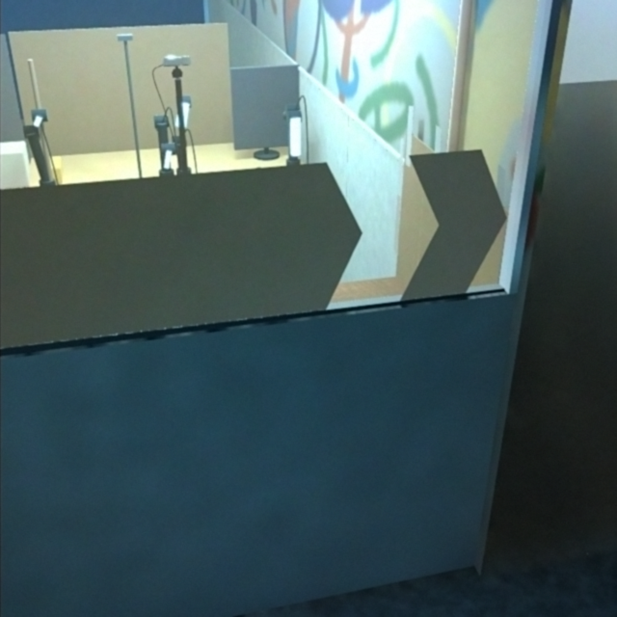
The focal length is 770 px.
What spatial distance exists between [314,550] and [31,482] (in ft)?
3.064

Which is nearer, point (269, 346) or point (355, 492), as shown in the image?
point (269, 346)

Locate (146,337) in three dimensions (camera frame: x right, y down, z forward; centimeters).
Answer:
(-42.0, 7.6, 198.4)

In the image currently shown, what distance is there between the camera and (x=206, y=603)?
2.497 m

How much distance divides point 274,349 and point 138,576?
87.8 cm

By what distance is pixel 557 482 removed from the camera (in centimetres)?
312.2

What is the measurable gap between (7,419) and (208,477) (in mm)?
590

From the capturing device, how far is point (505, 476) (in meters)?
3.152

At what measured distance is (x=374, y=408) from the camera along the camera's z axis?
2273 mm

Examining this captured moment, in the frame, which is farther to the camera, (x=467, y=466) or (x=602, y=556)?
(x=602, y=556)

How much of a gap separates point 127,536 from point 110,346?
0.662 m

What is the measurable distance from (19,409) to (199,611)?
0.982 metres

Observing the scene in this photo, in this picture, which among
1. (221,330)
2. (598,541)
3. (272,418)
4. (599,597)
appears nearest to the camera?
(221,330)

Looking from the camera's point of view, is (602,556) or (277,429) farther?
(602,556)

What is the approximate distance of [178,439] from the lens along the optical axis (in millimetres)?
2149

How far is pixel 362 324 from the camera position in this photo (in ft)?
6.944

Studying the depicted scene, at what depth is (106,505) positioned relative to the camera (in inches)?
86.54

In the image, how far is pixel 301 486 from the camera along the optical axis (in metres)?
2.351

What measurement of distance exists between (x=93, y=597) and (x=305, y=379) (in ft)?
3.180

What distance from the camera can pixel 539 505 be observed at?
9.869 ft

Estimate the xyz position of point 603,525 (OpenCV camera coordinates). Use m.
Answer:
(1.120, 0.827, 2.915)

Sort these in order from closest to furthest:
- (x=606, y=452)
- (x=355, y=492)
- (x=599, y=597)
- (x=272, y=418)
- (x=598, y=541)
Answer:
(x=272, y=418), (x=355, y=492), (x=599, y=597), (x=598, y=541), (x=606, y=452)

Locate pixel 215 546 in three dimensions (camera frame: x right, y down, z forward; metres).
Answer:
(-0.289, 0.738, 2.382)
